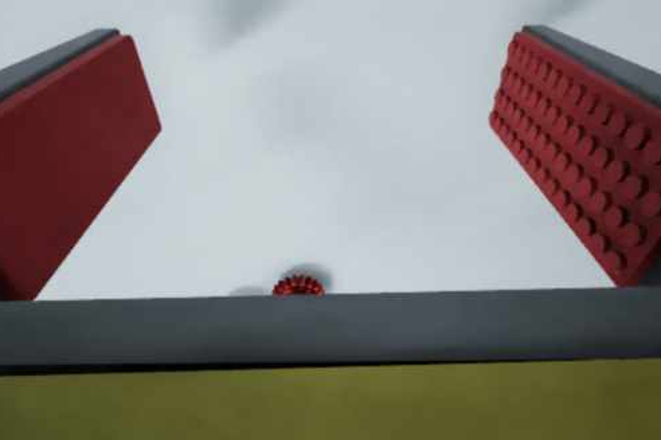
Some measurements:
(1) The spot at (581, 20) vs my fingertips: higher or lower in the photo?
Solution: higher
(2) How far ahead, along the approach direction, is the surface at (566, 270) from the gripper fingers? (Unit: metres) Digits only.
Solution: 0.03
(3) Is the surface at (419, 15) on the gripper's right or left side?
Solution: right
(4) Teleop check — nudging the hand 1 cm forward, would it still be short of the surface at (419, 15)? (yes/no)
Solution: yes
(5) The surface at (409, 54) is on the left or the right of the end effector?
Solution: right
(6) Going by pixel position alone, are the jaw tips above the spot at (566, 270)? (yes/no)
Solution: yes
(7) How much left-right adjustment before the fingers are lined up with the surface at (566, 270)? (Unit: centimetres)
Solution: right by 12
